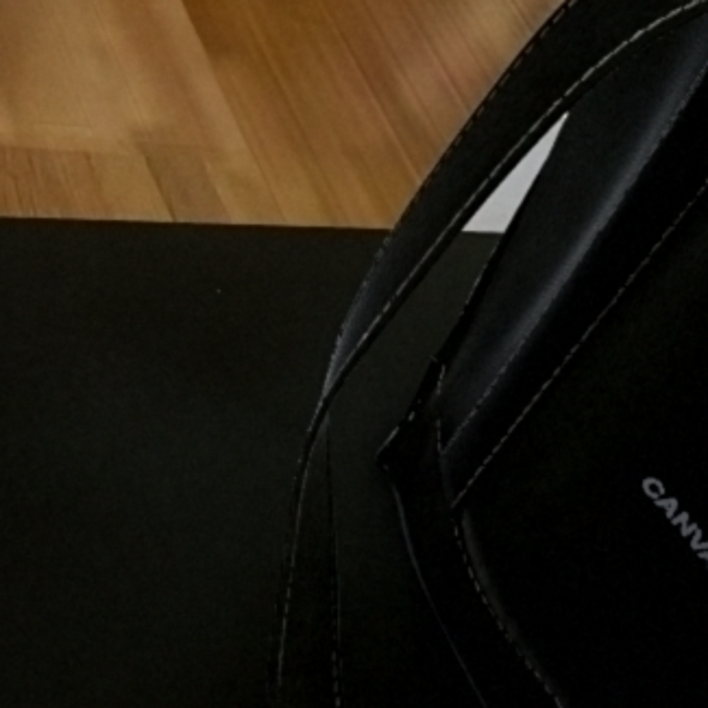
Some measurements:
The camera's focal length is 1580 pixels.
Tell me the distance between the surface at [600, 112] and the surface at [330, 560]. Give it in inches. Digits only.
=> 8.3
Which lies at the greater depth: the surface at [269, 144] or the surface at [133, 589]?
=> surface at [269, 144]
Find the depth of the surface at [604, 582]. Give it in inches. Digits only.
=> 20.3
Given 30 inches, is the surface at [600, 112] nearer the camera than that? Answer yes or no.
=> yes
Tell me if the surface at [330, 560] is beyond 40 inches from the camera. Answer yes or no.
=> no
